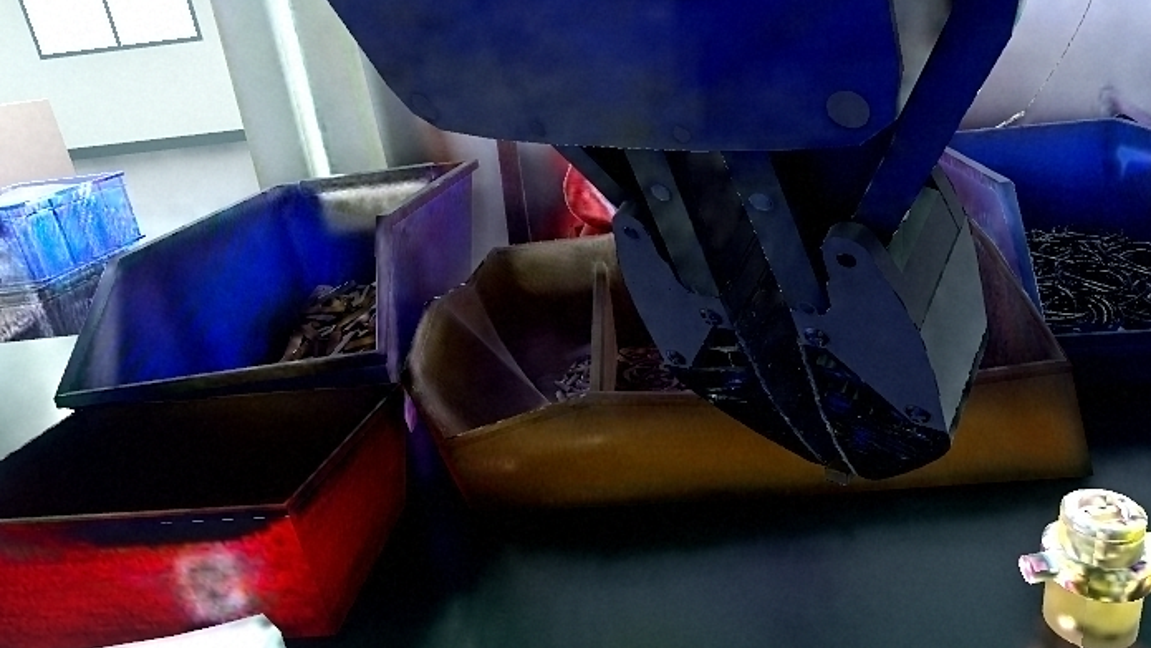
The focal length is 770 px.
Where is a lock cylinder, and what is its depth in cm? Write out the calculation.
Location: (1090, 602)
Opposite edges: (1055, 631), (1142, 509)
Span in the image = √((1142 − 1055)² + (631 − 509)²) = 150 px
Real span ≈ 4.1 cm
Depth = focal length × real span / span in the image = 770 × 4.1 / 150 = 21.0 cm
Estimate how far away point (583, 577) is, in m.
0.253
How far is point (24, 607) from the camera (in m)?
0.239
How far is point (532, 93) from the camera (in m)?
0.101
